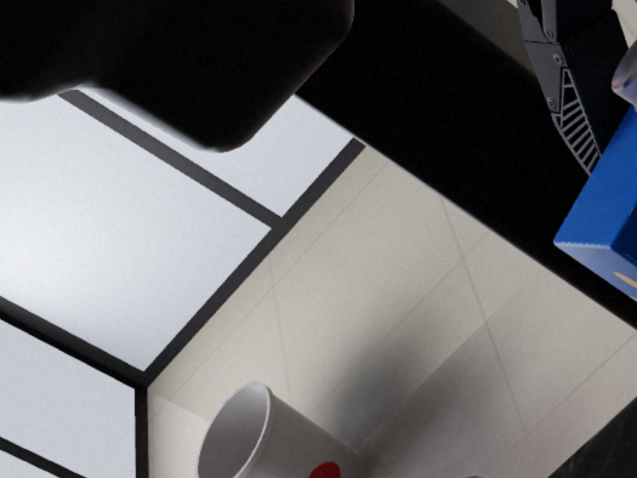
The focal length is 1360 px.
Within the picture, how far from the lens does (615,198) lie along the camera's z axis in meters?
0.46

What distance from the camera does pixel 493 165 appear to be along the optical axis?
4.150ft

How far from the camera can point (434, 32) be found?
1178 millimetres

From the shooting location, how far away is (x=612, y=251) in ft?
1.44

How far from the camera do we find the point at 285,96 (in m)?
1.02

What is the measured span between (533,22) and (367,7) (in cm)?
67.9

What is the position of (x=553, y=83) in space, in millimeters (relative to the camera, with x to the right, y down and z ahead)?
(87, -58, 503)

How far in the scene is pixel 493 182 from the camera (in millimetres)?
1276

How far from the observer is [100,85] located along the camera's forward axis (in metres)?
0.98

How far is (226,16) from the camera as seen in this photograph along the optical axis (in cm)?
95.7

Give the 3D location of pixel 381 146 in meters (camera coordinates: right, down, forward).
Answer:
(0.058, -0.085, 1.244)

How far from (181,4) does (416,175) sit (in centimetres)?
38.6

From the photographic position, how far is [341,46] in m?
1.18

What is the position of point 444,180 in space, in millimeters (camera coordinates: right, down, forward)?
(118, -55, 1271)
